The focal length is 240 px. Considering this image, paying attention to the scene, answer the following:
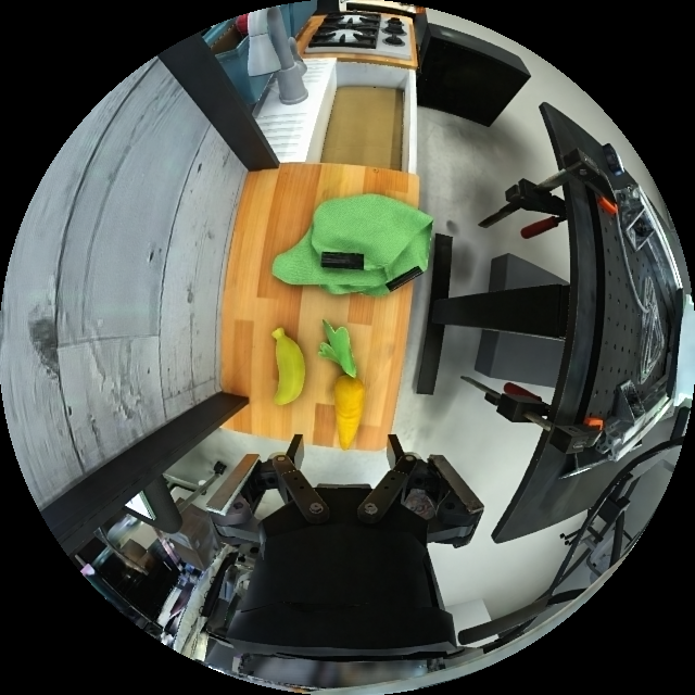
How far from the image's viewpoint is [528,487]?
17.9 cm

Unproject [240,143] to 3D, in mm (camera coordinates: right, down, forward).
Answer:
(-130, -247, 197)

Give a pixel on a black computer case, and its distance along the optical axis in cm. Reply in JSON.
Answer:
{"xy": [441, 91], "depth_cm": 57.5}

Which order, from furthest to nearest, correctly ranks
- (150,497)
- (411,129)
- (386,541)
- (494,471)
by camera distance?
(494,471), (150,497), (411,129), (386,541)

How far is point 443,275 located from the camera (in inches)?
31.34

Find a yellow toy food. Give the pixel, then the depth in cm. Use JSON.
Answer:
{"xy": [288, 390], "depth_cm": 27.4}

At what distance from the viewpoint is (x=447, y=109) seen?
68.1 cm

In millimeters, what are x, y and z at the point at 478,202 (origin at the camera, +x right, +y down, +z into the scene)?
(556, -616, 788)

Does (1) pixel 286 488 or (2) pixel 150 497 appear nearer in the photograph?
(1) pixel 286 488

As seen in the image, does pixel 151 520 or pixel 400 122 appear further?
pixel 151 520

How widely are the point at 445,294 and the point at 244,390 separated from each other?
74.6 centimetres

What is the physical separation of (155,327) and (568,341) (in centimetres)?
39.3

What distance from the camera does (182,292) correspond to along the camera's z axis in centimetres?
20.6

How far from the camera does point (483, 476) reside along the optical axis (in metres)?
0.96

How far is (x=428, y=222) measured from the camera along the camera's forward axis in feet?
0.85

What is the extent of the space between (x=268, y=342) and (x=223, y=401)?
0.10m

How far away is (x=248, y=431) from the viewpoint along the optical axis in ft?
1.03

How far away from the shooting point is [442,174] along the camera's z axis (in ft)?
2.54

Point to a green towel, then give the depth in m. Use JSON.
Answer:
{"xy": [358, 252], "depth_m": 0.270}

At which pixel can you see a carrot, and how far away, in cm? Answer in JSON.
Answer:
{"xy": [345, 394], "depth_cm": 26.6}

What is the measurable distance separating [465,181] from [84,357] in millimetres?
1205
